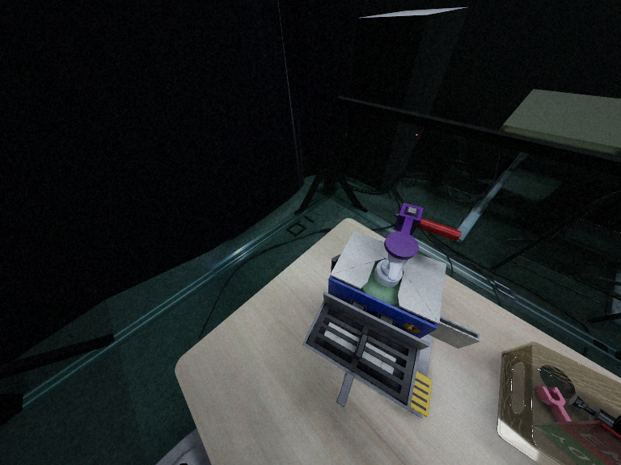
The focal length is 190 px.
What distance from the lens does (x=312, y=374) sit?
379 mm

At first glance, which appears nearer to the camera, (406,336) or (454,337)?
(406,336)

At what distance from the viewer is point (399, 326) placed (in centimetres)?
26.8

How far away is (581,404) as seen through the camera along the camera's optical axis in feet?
0.980

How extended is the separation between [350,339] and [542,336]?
17.88 inches

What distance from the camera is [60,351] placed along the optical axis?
87.3cm

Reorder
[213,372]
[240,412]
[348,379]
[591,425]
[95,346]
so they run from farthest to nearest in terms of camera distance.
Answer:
[95,346]
[213,372]
[240,412]
[348,379]
[591,425]

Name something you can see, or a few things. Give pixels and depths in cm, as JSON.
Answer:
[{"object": "dark grey slotted tray", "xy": [365, 337], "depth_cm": 24.0}]

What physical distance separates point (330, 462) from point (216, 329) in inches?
12.62

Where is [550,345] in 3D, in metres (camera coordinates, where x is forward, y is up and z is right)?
(0.386, -0.229, 0.487)

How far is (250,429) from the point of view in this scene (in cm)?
33.3

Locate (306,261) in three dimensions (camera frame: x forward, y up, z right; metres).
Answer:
(0.548, -0.083, -0.013)

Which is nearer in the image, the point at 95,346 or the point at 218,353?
the point at 218,353

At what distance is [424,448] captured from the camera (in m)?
0.308

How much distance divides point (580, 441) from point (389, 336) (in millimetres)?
155

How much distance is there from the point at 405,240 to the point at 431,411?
34.2 centimetres

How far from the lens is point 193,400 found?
364mm

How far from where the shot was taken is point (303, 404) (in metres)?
0.351
